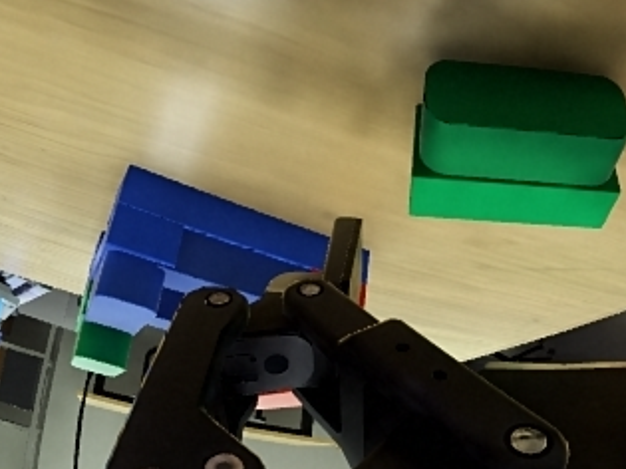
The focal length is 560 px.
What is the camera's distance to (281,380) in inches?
4.54

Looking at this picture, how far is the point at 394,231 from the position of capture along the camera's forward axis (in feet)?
0.859

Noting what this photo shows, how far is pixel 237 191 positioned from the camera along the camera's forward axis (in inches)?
9.74

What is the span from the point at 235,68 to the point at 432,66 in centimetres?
6.2

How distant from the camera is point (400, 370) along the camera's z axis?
83mm

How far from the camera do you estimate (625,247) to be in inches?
9.65

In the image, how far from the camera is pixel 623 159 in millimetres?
181

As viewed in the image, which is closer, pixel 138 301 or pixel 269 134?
pixel 269 134

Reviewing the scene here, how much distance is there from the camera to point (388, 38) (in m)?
0.149

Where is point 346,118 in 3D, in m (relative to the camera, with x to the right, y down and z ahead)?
(0.011, -0.039, 0.186)

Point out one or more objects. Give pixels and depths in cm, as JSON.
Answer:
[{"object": "green block", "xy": [469, 146], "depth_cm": 14.3}, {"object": "long blue block", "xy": [118, 287], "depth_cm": 22.0}]

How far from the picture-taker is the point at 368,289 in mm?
342

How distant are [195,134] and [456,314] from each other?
0.235m

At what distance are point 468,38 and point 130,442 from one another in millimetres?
128

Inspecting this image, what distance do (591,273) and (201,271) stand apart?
204mm

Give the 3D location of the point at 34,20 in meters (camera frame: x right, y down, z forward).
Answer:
(-0.094, -0.067, 0.159)
